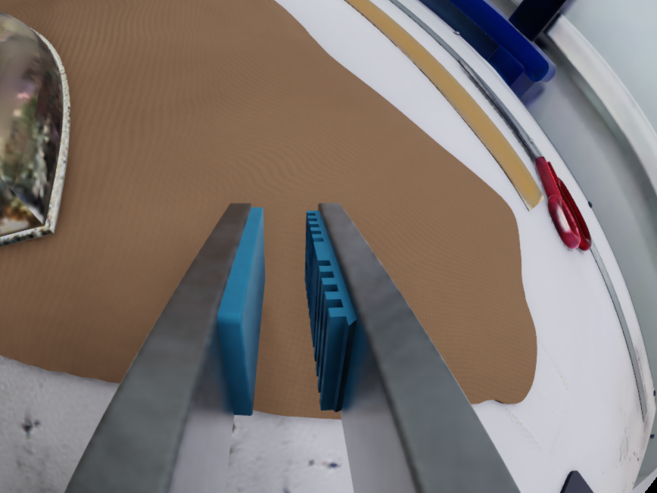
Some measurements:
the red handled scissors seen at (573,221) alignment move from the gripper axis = right: 309 mm and down: 51 mm
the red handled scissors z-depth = 241 mm
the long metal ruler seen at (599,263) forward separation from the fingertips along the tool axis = 133 mm
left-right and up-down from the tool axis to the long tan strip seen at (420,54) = right: 164 mm and up: 115 mm
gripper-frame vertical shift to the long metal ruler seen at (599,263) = down: 107 mm
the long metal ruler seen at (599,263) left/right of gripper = right
